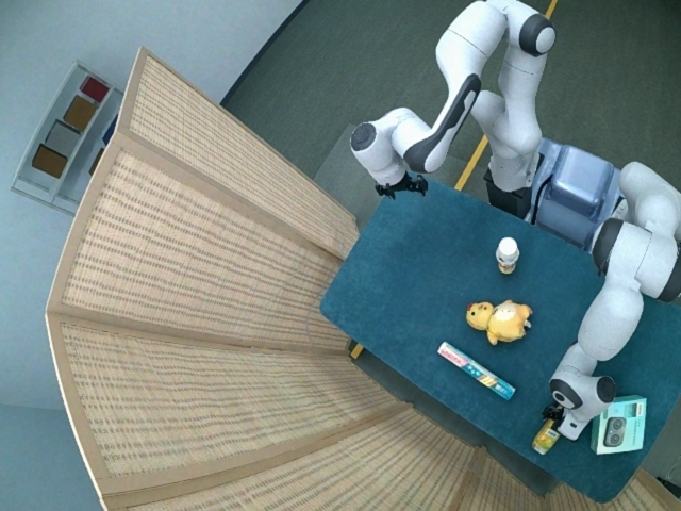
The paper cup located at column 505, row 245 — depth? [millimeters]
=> 899
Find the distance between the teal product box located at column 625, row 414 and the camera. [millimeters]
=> 694
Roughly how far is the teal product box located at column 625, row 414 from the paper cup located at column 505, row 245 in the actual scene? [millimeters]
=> 664
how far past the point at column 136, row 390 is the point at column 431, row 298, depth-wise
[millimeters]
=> 526
